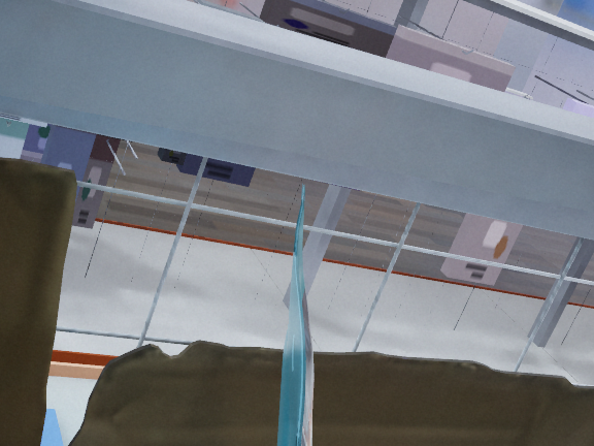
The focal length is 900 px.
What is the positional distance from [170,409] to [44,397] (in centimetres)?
5.3

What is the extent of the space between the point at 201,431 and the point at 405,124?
0.539ft

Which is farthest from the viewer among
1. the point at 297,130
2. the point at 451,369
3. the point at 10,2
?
the point at 451,369

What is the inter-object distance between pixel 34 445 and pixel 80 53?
17.8cm

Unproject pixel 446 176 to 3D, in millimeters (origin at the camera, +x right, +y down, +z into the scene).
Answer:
(65, -20, 386)

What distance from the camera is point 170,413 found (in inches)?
15.50

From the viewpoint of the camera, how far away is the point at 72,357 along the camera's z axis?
1.82 metres

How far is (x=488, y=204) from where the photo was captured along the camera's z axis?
436mm

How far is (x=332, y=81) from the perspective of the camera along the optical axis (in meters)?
0.34

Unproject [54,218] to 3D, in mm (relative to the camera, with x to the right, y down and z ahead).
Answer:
(-90, -2, 336)

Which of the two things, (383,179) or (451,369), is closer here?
(383,179)

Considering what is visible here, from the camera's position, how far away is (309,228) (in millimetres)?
414

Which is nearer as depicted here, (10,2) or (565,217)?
(10,2)

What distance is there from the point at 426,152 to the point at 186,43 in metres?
0.12

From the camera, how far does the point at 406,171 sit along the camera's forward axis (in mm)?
377

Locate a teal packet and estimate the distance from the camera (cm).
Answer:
[299, 330], 16.4 cm

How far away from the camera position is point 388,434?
17.75 inches

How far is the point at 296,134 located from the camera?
35.0cm
